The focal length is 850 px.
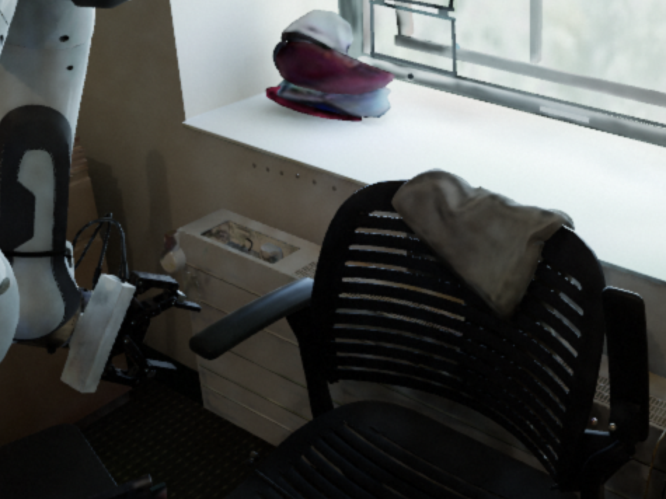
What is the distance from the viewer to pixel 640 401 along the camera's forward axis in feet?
3.255

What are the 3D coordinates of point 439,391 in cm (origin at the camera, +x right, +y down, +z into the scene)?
(16.6, 22.1, 130.1)

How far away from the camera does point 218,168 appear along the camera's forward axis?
1.756m

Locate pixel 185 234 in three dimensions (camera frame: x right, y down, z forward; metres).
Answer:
(-0.277, -0.026, 1.705)

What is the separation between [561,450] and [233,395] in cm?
91.1

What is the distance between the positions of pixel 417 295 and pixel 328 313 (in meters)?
0.139

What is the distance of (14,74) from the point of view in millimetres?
800

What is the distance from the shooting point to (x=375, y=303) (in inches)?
50.04

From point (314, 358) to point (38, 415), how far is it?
906 mm

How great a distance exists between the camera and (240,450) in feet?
6.592

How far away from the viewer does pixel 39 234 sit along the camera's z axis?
859 mm

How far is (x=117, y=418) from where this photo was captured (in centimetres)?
213.9

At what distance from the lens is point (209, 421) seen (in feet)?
6.922

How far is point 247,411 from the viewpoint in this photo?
182.1 centimetres

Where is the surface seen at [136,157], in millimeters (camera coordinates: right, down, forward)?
(-414, -196, 1926)
